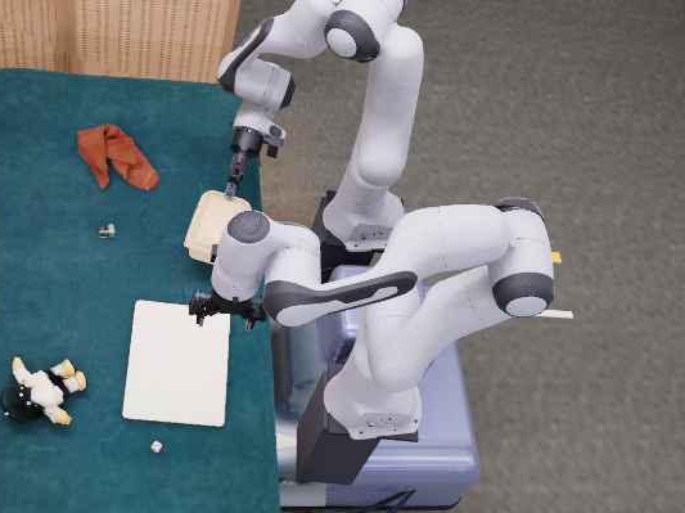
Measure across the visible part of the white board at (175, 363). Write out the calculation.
True size ≈ 22.0 cm
Edge pixels: (128, 359), (227, 369)
Apparent size = √((227 - 128)² + (369 - 359)²) = 100 px
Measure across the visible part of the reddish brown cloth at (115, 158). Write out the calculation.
True size ≈ 12.7 cm
Edge pixels: (93, 173), (135, 146)
Apparent size = √((135 - 93)² + (173 - 146)²) = 50 px
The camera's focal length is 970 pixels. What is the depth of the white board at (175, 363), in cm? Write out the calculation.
Depth = focal length × true size / apparent size = 970 × 22.0 / 100 = 213.4 cm
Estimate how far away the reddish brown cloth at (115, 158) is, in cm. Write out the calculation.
Depth = focal length × true size / apparent size = 970 × 12.7 / 50 = 246.4 cm
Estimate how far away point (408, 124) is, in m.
2.08
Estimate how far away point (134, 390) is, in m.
2.10
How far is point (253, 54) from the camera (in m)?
2.15
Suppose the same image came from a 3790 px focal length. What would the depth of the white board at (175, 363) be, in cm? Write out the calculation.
Depth = focal length × true size / apparent size = 3790 × 22.0 / 100 = 833.8 cm
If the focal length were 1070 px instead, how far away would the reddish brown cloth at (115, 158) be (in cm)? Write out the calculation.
Depth = focal length × true size / apparent size = 1070 × 12.7 / 50 = 271.8 cm
